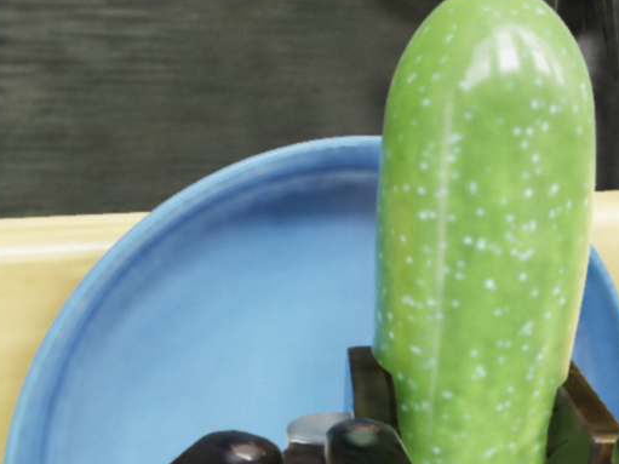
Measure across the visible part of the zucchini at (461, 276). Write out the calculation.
Actual size ≈ 3.9 cm
Endpoints: (374, 269), (583, 286)
Apparent size = √((583 − 374)² + (286 − 269)²) = 210 px
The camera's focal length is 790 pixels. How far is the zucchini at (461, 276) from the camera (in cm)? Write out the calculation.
Depth = focal length × actual size / apparent size = 790 × 3.9 / 210 = 14.7 cm
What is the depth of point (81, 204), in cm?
92.3
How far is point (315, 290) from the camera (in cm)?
22.3
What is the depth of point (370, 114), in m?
1.01
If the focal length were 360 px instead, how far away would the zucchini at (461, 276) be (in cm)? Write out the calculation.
Depth = focal length × actual size / apparent size = 360 × 3.9 / 210 = 6.7 cm
